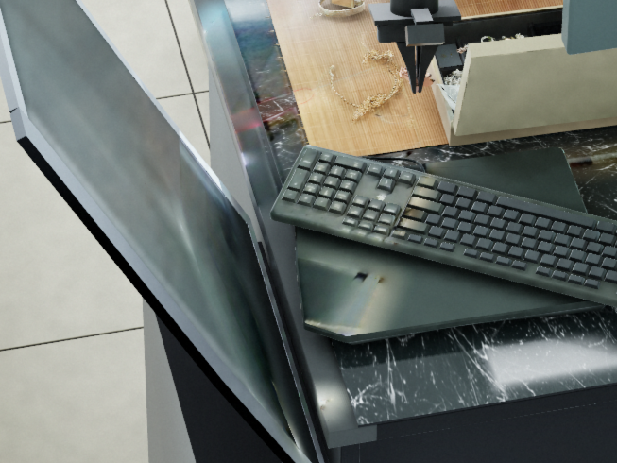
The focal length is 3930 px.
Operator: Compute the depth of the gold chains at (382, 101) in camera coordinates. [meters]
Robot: 4.69
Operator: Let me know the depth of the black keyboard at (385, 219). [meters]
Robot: 4.49
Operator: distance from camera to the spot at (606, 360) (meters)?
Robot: 4.40
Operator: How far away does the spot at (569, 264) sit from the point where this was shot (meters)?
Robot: 4.44
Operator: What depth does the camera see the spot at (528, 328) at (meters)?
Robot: 4.44
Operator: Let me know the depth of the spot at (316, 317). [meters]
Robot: 4.41
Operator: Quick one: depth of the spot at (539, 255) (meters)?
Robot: 4.45
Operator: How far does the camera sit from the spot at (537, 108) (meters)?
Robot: 4.57
